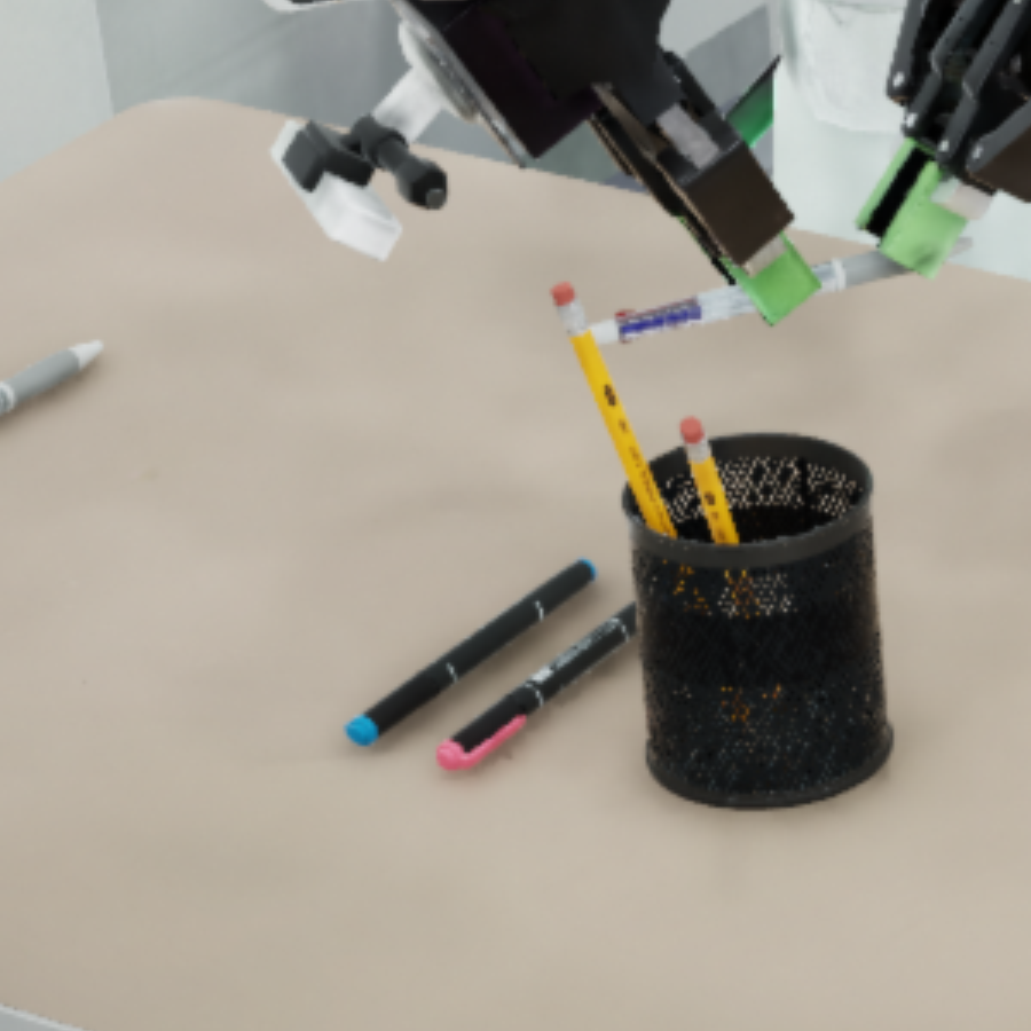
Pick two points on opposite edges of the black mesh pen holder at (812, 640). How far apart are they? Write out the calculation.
True size ~ 12.7 cm
Edges: (742, 433), (773, 809)
Size in the image = sqrt((773 - 742)**2 + (809 - 433)**2) = 377 px
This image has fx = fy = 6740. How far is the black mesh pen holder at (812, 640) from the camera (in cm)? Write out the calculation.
Distance = focal length * true size / size in the image = 6740 * 12.7 / 377 = 227.1 cm
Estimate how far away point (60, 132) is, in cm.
411.9
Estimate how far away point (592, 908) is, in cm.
216.0
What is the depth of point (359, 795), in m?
2.238
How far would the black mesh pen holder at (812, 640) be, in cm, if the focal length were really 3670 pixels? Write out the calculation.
Distance = focal length * true size / size in the image = 3670 * 12.7 / 377 = 123.6 cm
